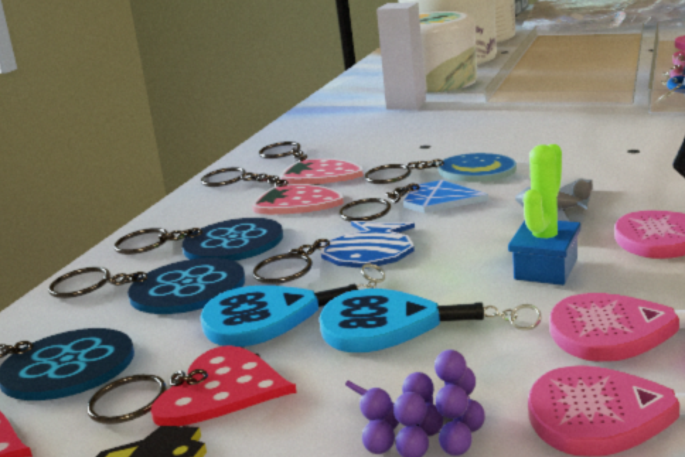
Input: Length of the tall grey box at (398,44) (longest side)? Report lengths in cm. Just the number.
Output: 8.2
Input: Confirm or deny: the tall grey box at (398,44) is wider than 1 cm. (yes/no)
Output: yes
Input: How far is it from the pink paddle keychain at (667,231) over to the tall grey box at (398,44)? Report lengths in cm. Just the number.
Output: 30.3
